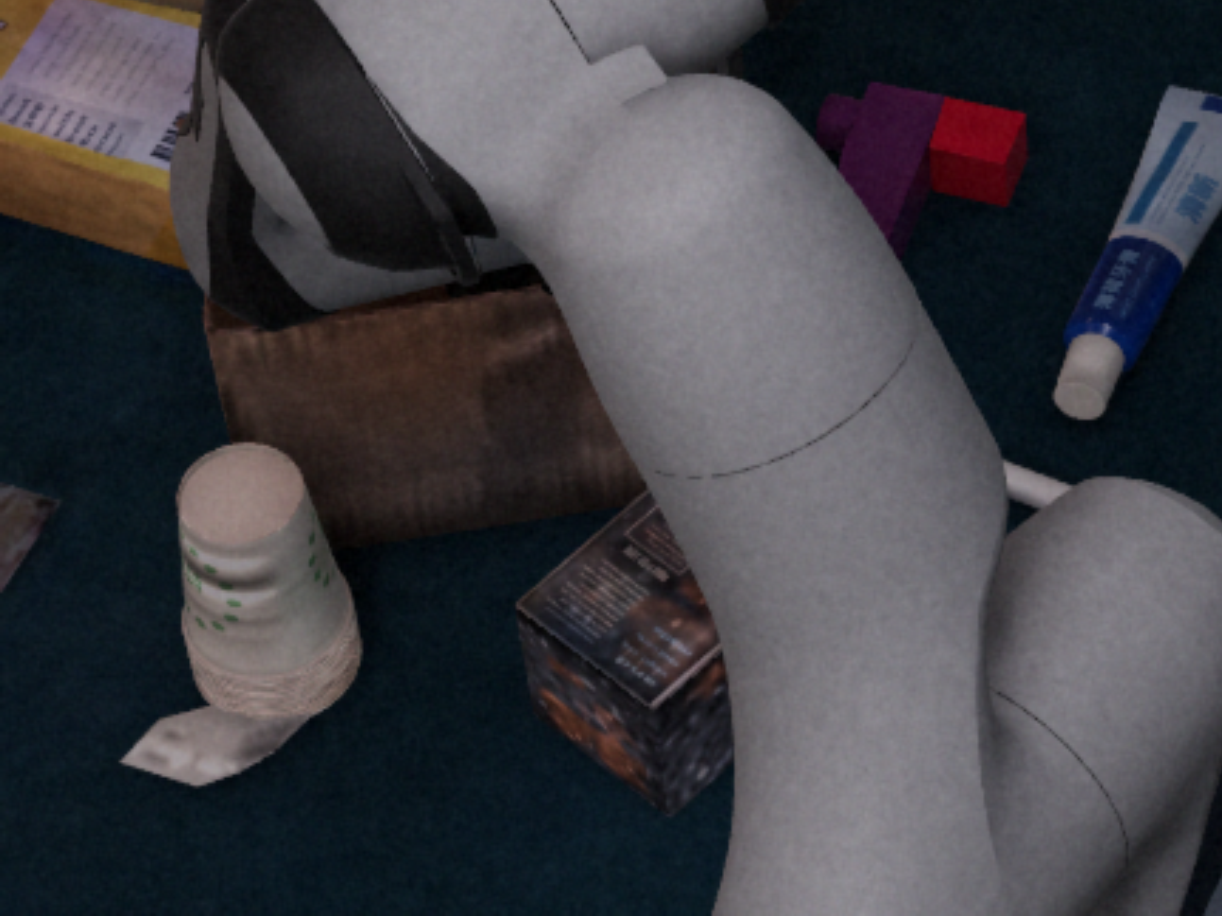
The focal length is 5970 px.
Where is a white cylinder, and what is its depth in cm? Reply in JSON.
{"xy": [276, 562], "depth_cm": 248.6}
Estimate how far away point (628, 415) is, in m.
1.957
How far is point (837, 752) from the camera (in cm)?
199.9
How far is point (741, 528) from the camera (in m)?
1.965
